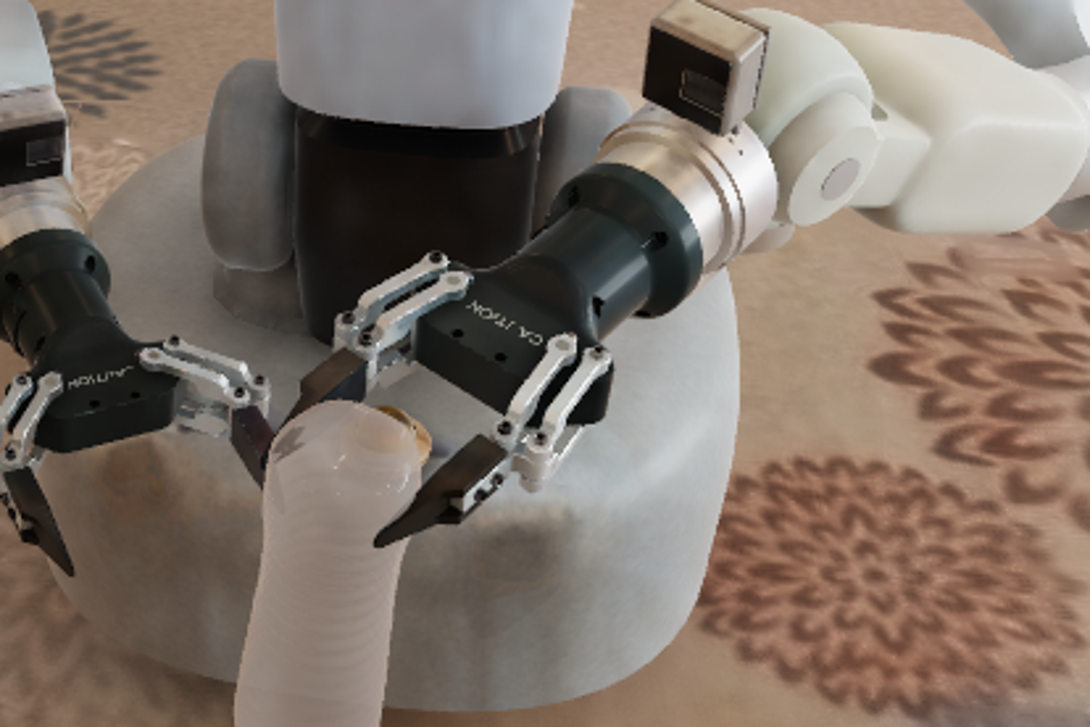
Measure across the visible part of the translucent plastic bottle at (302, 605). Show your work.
Real size ≈ 5.3 cm
Opposite edges: (255, 597), (391, 620)
Size in the image = √((391 - 255)² + (620 - 597)²) = 138 px
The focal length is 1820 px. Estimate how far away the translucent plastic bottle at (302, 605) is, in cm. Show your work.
Depth = focal length × real size / size in the image = 1820 × 5.3 / 138 = 69.9 cm
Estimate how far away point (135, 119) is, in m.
2.149
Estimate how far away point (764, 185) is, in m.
0.759
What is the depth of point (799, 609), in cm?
142.2
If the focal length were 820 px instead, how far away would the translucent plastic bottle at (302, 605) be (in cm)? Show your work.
Depth = focal length × real size / size in the image = 820 × 5.3 / 138 = 31.5 cm
